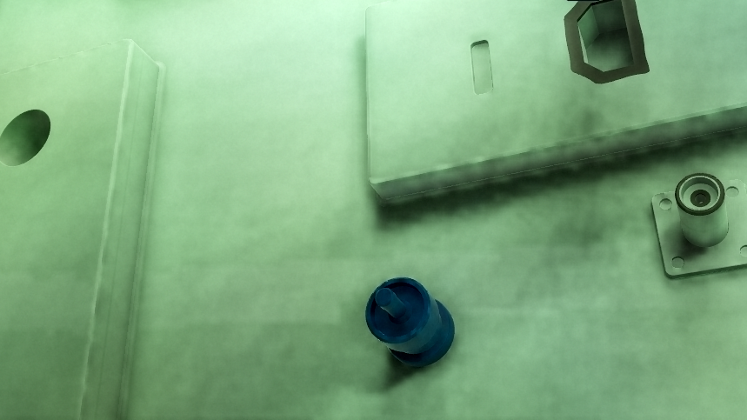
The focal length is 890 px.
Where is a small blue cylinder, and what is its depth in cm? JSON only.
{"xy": [402, 313], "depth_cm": 16.9}
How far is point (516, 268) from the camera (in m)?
0.182
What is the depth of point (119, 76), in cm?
23.2
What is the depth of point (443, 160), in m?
0.190
